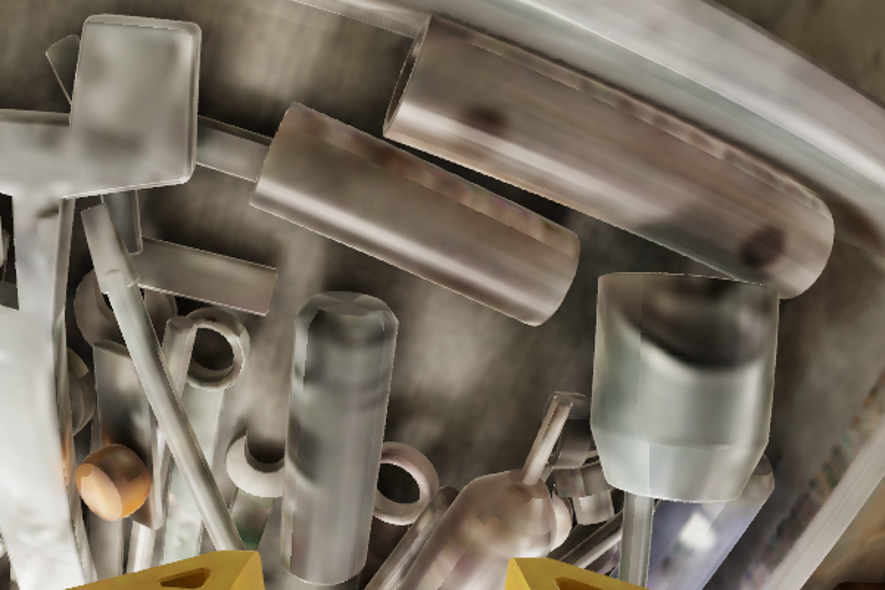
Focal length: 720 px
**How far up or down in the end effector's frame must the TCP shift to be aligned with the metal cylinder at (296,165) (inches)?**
Up 1.7in

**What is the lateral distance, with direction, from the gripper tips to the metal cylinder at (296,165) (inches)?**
Left 0.6in

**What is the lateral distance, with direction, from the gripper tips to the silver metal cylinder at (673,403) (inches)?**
Right 1.9in

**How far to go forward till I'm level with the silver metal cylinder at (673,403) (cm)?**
Approx. 3.2cm

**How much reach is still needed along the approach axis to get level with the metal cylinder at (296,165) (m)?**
Approx. 0.051m

